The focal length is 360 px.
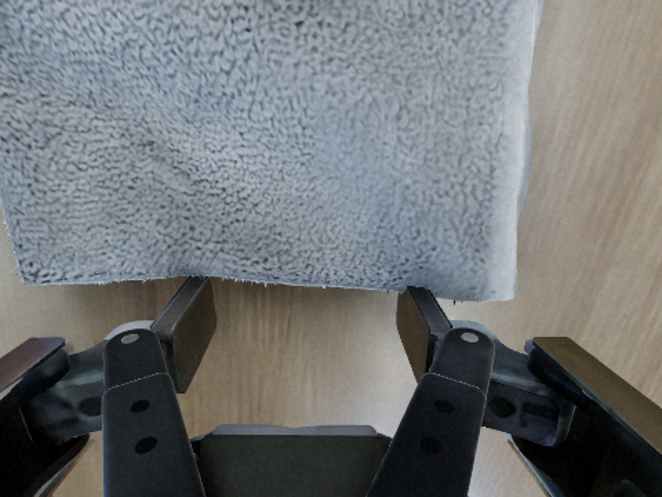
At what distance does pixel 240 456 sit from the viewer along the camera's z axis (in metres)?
0.06

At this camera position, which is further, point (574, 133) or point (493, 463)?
point (493, 463)

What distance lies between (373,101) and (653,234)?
5.09 inches

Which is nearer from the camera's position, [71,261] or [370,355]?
[71,261]

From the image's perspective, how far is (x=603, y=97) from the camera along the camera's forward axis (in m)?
0.13

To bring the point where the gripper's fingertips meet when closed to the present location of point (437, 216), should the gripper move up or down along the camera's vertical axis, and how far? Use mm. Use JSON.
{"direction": "up", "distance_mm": 27}

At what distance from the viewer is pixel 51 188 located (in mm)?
109

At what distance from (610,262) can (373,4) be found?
0.440ft

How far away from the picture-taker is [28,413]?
0.255ft

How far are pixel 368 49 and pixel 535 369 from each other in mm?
89

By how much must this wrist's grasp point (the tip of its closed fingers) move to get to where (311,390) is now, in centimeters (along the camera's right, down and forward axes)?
(0.0, 4.8, 2.5)

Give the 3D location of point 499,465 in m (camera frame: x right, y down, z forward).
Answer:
(0.084, 0.108, 0.186)

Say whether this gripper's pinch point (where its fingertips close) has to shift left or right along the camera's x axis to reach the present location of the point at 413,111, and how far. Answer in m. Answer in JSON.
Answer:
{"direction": "right", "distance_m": 0.032}

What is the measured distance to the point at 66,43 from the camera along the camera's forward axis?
95 mm

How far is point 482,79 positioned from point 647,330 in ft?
0.45

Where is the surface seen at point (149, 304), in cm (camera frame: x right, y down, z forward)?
(-7.6, 2.3, 14.9)

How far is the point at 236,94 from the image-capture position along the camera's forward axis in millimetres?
99

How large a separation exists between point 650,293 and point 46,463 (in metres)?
0.21

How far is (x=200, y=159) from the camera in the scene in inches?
4.48

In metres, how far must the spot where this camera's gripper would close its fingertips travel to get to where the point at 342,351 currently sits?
0.04

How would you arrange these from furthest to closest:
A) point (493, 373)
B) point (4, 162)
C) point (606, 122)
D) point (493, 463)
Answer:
point (493, 463), point (606, 122), point (4, 162), point (493, 373)

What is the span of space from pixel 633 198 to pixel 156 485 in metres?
0.17

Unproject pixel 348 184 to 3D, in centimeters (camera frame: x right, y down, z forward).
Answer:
(0.5, -2.0, 11.1)

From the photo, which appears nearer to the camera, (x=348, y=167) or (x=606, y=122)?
(x=348, y=167)

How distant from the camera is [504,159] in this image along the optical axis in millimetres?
110

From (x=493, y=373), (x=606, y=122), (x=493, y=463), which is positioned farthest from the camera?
(x=493, y=463)

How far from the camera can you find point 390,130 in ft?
0.33
